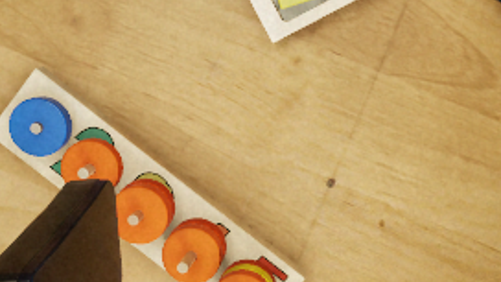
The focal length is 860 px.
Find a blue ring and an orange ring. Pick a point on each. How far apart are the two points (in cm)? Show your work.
Blue ring: pixel (50, 133), depth ~ 52.7 cm
Orange ring: pixel (199, 246), depth ~ 52.4 cm
Gap in the image plane ~ 11.5 cm
Depth gap = 52.7 - 52.4 = 0.3 cm
Distance = sqrt(gap in the image plane**2 + depth gap**2) = sqrt(11.5**2 + 0.3**2) = 11.5 cm
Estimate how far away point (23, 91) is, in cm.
53.3
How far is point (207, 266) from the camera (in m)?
0.526
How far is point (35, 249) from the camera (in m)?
0.117
